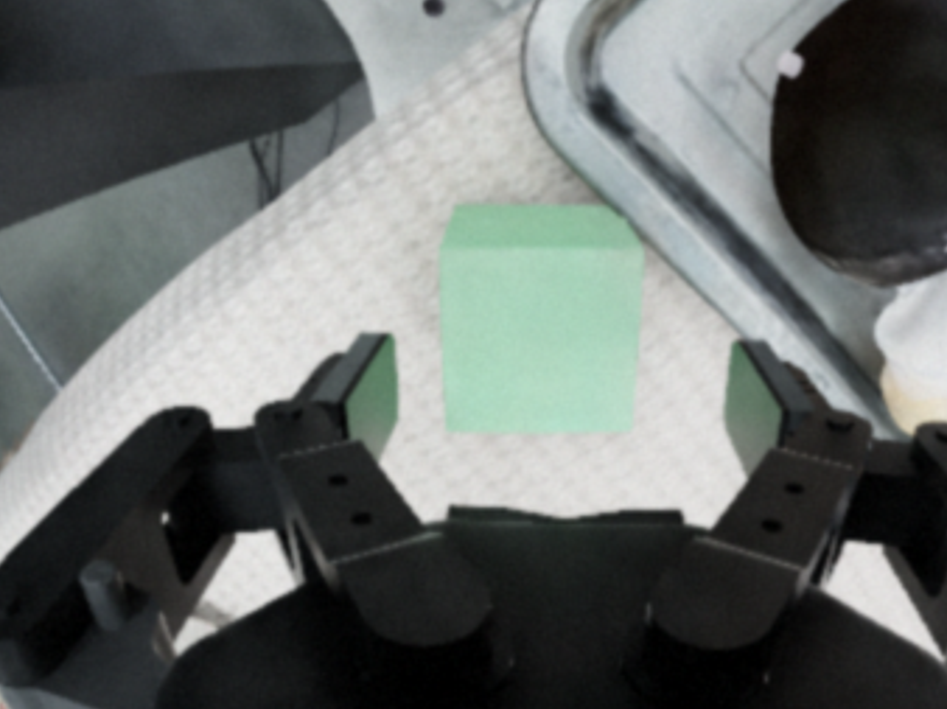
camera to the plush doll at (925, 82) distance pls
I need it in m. 0.138 m
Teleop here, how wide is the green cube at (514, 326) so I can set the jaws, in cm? 4.9 cm
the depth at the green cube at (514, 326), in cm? 16.9 cm
